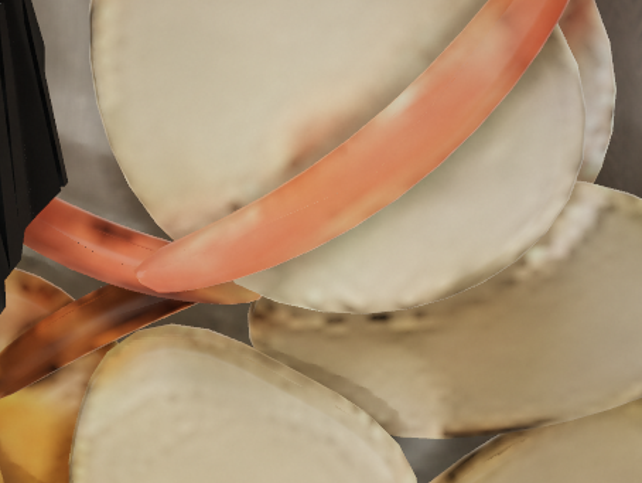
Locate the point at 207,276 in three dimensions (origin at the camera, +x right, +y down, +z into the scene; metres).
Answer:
(-0.011, 0.003, 0.098)

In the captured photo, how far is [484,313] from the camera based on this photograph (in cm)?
10.9

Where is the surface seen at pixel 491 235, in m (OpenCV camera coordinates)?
(0.016, -0.001, 0.098)

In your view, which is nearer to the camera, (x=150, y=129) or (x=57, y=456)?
(x=150, y=129)

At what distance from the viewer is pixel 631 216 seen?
0.333ft

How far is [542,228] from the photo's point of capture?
0.322ft

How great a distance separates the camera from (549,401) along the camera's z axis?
11.7 centimetres

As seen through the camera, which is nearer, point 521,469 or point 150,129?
point 150,129

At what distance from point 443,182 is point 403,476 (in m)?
0.037

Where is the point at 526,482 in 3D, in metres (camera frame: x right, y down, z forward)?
(0.025, 0.029, 0.125)

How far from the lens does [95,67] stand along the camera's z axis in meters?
0.092

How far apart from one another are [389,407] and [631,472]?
33 mm

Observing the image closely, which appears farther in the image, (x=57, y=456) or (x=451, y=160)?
(x=57, y=456)

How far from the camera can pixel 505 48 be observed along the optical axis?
0.084m

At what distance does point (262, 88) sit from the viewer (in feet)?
0.303

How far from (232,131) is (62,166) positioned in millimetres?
16

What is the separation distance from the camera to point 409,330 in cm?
11.1

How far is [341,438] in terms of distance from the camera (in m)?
0.113

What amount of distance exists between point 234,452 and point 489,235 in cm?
3.8

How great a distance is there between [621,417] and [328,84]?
58 mm

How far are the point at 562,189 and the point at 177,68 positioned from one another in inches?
1.47
